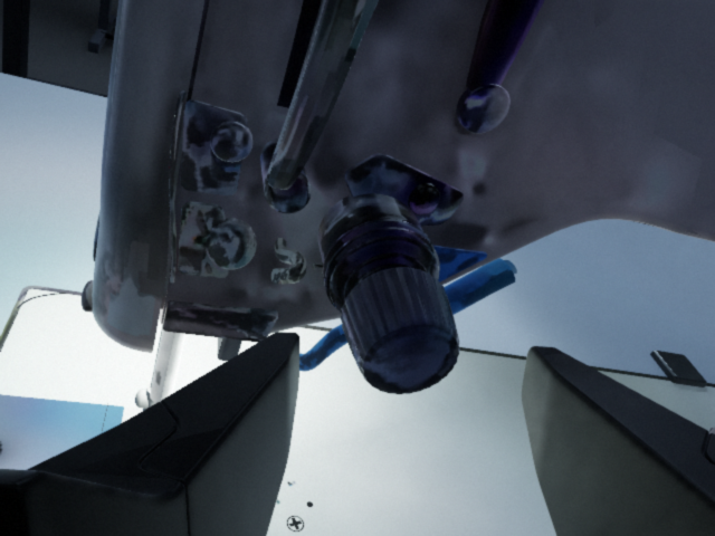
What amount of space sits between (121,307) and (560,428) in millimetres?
106

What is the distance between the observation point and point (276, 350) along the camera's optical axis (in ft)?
0.312

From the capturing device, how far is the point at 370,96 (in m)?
0.126

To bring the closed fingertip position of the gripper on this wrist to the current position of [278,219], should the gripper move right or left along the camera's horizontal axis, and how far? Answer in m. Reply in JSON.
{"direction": "left", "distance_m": 0.027}

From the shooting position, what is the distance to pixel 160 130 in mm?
123

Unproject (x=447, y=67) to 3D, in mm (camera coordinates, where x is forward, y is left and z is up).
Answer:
(125, -18, 40)

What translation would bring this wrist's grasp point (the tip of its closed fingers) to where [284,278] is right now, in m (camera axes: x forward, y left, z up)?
(0.022, 0.025, 0.015)

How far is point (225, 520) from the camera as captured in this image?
0.226 feet

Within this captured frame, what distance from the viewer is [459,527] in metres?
0.238

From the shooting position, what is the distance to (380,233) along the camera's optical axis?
0.413 feet

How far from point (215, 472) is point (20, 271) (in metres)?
0.253

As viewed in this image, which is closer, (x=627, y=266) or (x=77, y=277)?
(x=77, y=277)

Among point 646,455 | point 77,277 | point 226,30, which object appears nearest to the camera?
point 646,455

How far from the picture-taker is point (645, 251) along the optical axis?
0.539m

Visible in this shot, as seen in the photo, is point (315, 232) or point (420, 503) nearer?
point (315, 232)

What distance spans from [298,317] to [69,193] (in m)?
0.234

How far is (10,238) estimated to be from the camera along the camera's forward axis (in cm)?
29.3

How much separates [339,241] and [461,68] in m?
0.043

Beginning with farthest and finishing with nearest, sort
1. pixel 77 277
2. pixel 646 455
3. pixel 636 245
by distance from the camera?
pixel 636 245 > pixel 77 277 > pixel 646 455

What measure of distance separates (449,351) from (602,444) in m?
0.040

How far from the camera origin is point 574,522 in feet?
0.278

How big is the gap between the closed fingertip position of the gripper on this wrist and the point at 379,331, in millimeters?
9

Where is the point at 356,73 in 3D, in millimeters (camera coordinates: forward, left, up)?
(123, 0, 38)

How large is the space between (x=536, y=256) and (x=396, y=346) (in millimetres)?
374

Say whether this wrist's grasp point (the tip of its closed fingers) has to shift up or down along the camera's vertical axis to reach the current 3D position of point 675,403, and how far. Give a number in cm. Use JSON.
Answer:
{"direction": "down", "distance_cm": 6.0}

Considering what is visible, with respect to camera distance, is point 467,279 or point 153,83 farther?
point 467,279

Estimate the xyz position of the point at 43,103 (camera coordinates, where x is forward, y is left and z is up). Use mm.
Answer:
(415, 208, 109)
